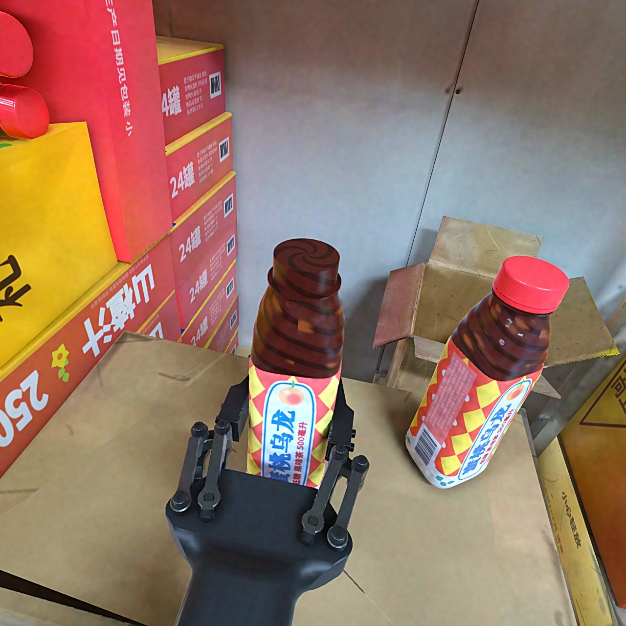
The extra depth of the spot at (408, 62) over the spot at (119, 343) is 16.9 centimetres.
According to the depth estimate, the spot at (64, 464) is 34.6 centimetres from the camera.
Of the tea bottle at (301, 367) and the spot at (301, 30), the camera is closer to the tea bottle at (301, 367).
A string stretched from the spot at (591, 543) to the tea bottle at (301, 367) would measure 79.5 centimetres.
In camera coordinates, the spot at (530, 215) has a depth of 72.1 centimetres.
